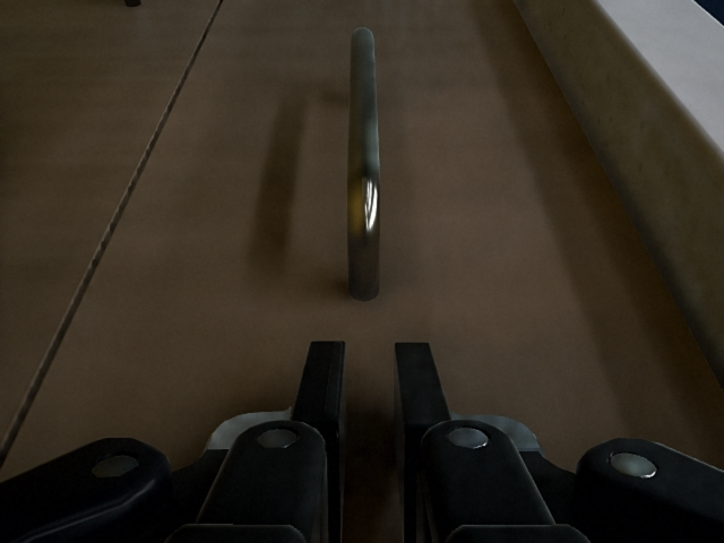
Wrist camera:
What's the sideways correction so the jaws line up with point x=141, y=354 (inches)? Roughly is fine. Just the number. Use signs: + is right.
-2

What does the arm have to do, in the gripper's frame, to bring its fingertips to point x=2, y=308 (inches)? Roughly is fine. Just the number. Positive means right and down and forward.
[-4, +0, +1]

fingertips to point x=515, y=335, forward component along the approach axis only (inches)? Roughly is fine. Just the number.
1

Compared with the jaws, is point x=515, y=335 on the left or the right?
right

